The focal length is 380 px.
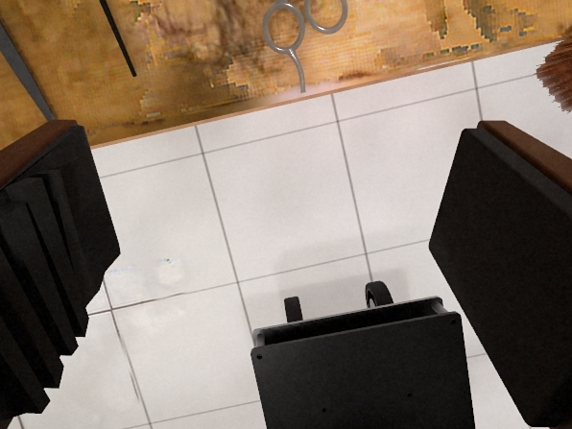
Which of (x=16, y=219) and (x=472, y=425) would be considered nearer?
(x=16, y=219)

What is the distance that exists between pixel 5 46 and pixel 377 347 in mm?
838

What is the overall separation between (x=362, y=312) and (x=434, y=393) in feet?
0.749

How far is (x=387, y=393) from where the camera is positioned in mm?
869

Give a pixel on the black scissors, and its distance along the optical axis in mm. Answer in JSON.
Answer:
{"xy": [28, 81], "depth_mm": 196}

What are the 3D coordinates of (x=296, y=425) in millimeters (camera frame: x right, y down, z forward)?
(22, 482, 873)

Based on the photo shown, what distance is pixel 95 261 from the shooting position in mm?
64

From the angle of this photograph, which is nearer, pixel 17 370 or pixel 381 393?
pixel 17 370

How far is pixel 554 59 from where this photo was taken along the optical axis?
20.6cm

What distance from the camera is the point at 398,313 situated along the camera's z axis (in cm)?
93.6

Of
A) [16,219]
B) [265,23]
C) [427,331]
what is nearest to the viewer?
[16,219]

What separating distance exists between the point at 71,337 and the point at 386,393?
3.073ft

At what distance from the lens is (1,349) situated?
0.129ft

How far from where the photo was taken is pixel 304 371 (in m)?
0.852

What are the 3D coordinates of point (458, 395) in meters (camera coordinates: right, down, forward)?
(0.386, 0.408, 0.877)

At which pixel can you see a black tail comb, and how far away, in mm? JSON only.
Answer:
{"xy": [119, 39], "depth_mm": 195}

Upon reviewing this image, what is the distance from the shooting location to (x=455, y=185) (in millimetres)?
66

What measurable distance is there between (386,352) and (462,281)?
864 mm

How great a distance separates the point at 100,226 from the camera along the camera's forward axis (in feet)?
0.214
